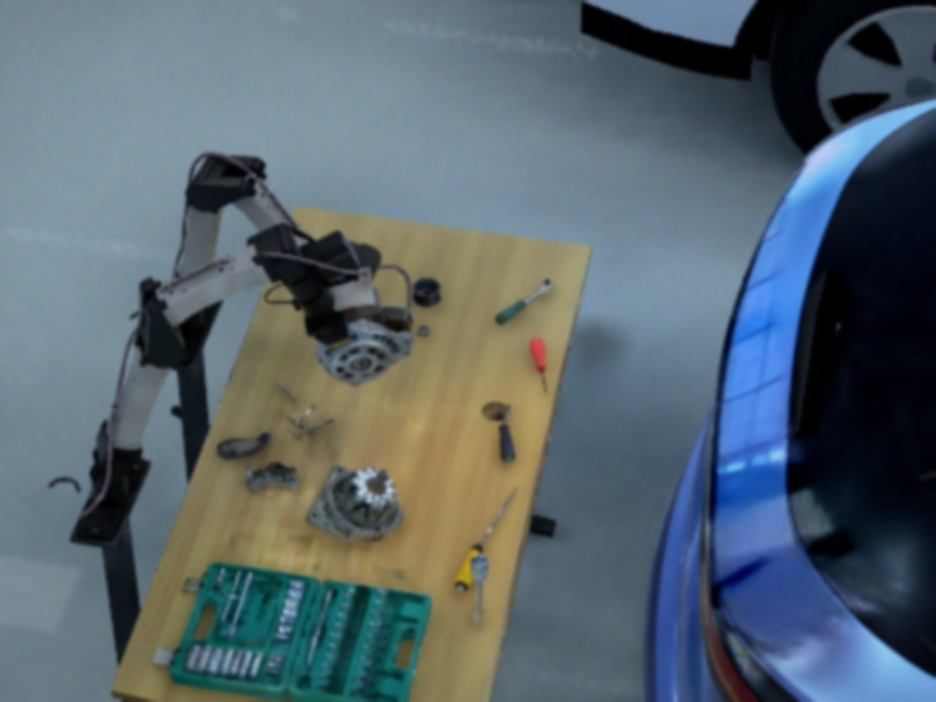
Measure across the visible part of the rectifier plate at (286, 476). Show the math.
Real span ≈ 9.4 cm
Edges: (245, 479), (295, 474)
Span in pixels = √((295 − 245)² + (479 − 474)²) = 50 px
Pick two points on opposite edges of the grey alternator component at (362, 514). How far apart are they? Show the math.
Real span ≈ 14.0 cm
Edges: (320, 491), (390, 530)
Span in pixels = √((390 − 320)² + (530 − 491)²) = 80 px
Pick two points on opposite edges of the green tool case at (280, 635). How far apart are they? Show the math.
Real span ≈ 39.1 cm
Edges: (188, 621), (418, 658)
Span in pixels = √((418 − 188)² + (658 − 621)²) = 233 px
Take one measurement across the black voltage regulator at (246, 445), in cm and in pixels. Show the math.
Real span ≈ 9.8 cm
Edges: (217, 452), (270, 440)
Span in pixels = √((270 − 217)² + (452 − 440)²) = 54 px
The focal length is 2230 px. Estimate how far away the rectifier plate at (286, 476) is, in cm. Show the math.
Depth = focal length × real span / span in pixels = 2230 × 9.4 / 50 = 419.2 cm
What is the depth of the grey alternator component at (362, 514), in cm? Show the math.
Depth = focal length × real span / span in pixels = 2230 × 14.0 / 80 = 390.2 cm
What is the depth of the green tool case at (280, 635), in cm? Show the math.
Depth = focal length × real span / span in pixels = 2230 × 39.1 / 233 = 374.2 cm
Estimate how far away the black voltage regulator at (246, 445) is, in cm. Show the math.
Depth = focal length × real span / span in pixels = 2230 × 9.8 / 54 = 404.7 cm
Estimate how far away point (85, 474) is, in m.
5.031
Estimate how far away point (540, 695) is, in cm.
458.8
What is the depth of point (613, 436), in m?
5.156
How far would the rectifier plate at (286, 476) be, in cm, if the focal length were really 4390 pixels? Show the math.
Depth = focal length × real span / span in pixels = 4390 × 9.4 / 50 = 825.3 cm
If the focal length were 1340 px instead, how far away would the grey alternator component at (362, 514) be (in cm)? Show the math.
Depth = focal length × real span / span in pixels = 1340 × 14.0 / 80 = 234.5 cm
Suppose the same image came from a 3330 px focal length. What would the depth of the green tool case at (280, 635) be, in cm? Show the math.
Depth = focal length × real span / span in pixels = 3330 × 39.1 / 233 = 558.8 cm
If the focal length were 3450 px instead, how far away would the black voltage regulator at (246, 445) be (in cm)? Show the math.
Depth = focal length × real span / span in pixels = 3450 × 9.8 / 54 = 626.1 cm
